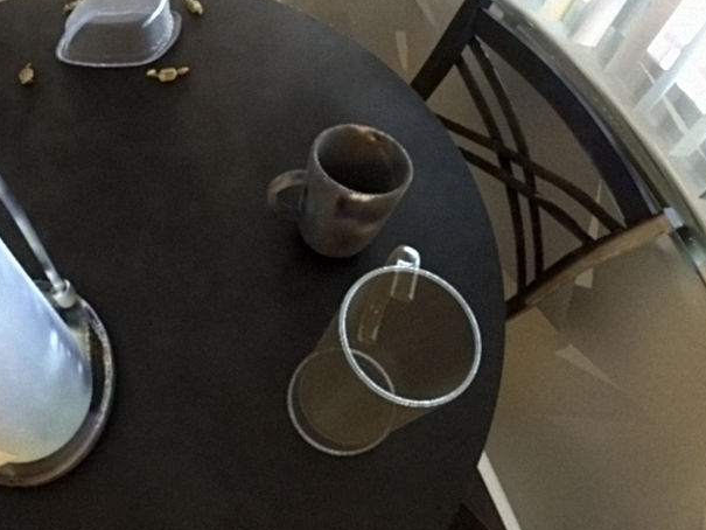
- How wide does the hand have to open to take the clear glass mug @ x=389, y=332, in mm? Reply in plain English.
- Looks like 74mm.
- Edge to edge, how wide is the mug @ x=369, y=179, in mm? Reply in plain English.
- Something like 121mm.
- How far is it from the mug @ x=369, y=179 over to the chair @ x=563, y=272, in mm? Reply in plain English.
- My estimate is 320mm.
